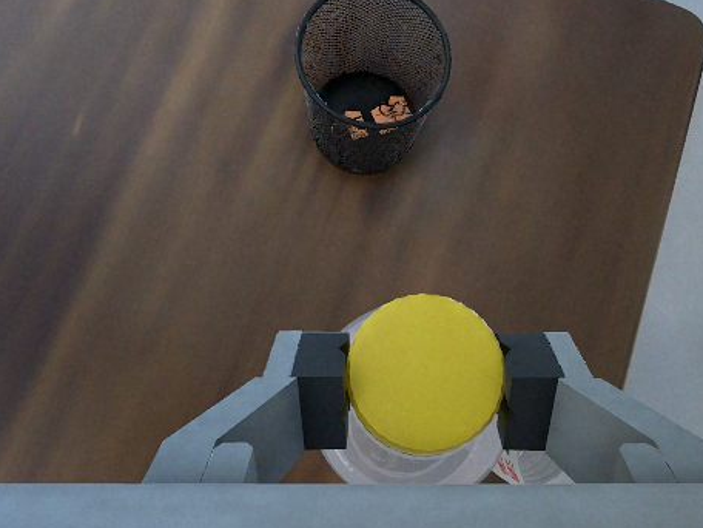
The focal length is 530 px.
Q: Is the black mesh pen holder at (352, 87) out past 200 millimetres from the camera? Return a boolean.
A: true
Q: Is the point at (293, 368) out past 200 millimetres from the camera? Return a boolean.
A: false
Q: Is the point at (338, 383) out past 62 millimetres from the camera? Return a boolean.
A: true
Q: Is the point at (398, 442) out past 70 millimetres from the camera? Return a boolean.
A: true
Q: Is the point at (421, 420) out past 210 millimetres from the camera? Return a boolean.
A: false
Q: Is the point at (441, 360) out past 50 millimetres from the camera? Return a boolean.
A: true
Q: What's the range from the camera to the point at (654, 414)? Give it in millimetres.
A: 81 millimetres
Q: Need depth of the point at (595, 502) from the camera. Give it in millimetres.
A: 58 millimetres
